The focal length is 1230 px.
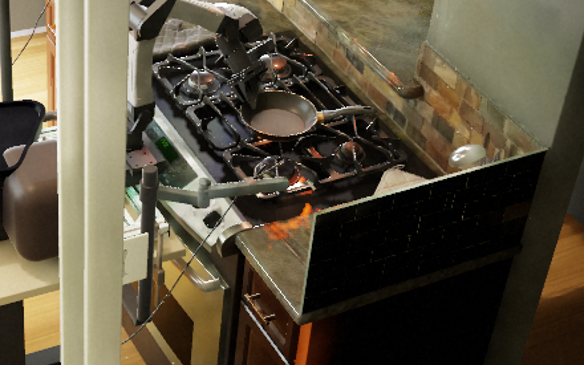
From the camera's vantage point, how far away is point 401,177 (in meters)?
3.210

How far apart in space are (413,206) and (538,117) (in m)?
0.400

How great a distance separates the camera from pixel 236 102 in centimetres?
343.9

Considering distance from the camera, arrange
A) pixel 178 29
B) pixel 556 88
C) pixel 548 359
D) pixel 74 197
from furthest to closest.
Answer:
pixel 548 359 > pixel 178 29 > pixel 556 88 > pixel 74 197

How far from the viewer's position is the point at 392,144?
129.31 inches

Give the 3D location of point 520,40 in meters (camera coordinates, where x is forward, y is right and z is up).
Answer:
(2.897, 0.540, 0.335)

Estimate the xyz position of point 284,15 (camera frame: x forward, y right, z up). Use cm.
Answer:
(385.7, -2.3, 52.6)

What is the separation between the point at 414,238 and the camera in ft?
9.310

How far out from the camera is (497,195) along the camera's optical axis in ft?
9.518

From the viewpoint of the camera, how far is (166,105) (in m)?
3.397

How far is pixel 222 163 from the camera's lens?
3210mm

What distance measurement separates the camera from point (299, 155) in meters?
3.176

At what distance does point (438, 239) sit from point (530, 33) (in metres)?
0.526

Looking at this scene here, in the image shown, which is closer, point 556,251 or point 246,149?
point 246,149

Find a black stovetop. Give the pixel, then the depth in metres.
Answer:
[392,145], 3.288 metres

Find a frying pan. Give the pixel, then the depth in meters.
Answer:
(295, 118), 3.213 meters

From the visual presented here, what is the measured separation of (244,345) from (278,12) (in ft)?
3.878

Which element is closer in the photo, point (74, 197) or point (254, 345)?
point (74, 197)

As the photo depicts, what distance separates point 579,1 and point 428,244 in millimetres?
653
